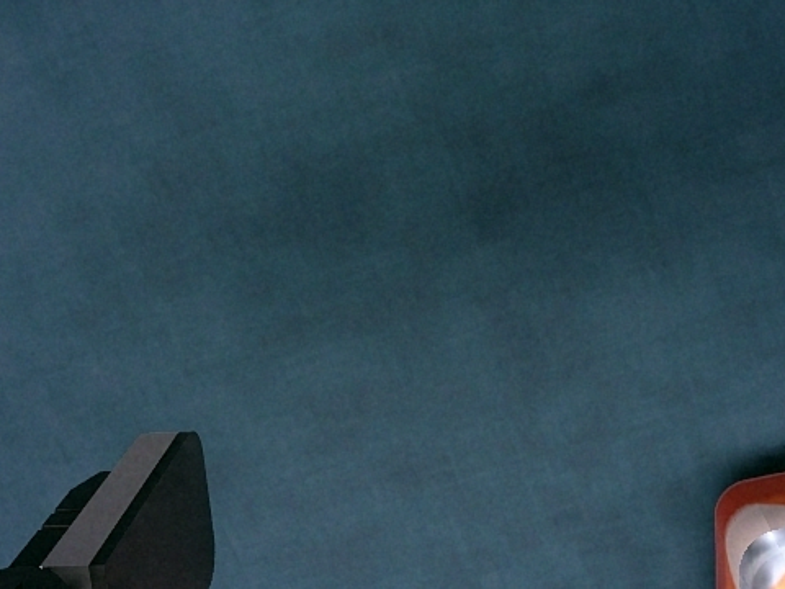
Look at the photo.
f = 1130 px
How far do the arm's fingertips sit from the point at (782,74), in inches? Just the number.
3.5

fingers -> the point at (33,46): lateral, vertical, depth, in inches? Just the number. Use signs: + is right and down and forward.
(-3.4, -2.0, 2.4)

Along the tool's pointing axis, how far past the tip is the point at (435,414), in inches? Just the number.
2.4

If you want to line up with the point at (435,414), is it a left or a right move?
left

